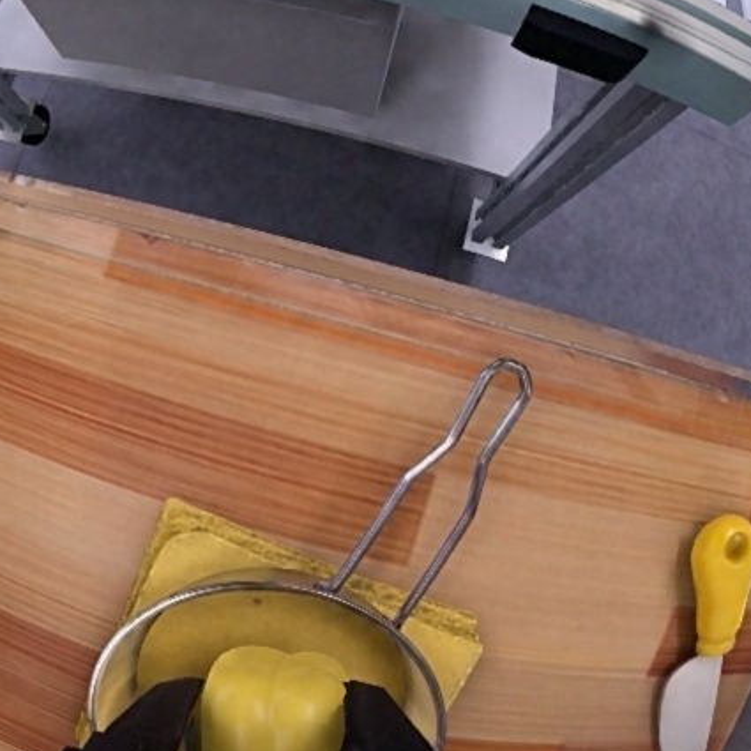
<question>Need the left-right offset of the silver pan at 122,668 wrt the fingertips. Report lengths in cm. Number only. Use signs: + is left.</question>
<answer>4.8</answer>
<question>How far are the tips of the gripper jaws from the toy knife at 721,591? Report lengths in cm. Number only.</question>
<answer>15.4</answer>
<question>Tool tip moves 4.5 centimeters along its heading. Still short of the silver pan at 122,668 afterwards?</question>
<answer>No.</answer>
